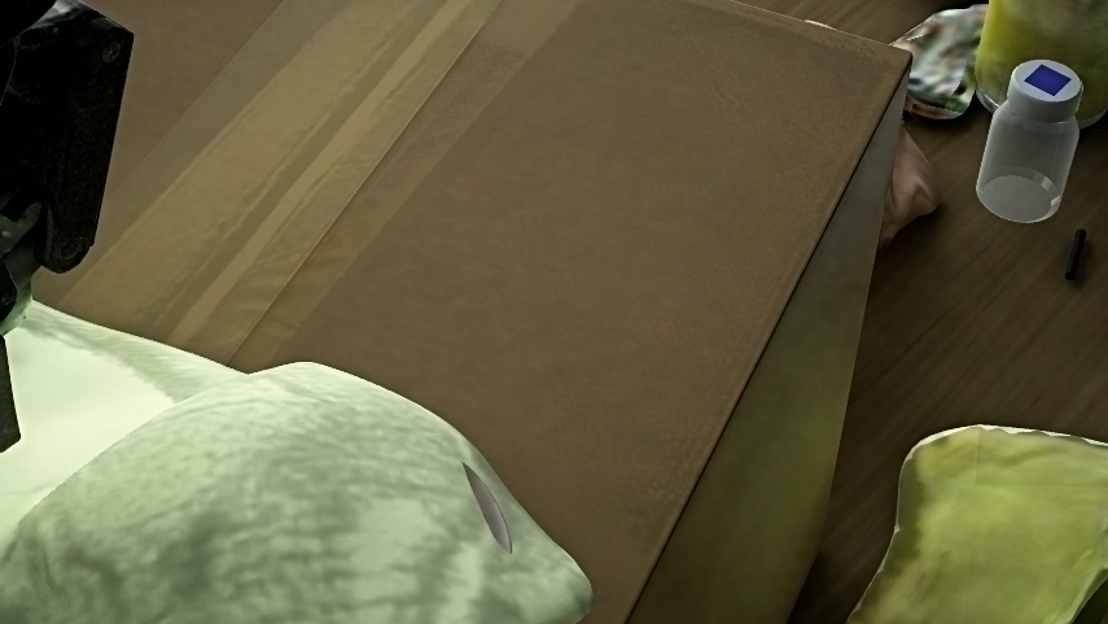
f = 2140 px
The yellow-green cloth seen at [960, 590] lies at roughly 0.820 meters from the camera.
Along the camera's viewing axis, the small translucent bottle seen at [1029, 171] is 0.969 meters out.
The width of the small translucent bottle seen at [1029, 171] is 0.040 meters.
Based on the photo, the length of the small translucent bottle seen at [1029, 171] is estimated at 0.076 meters.
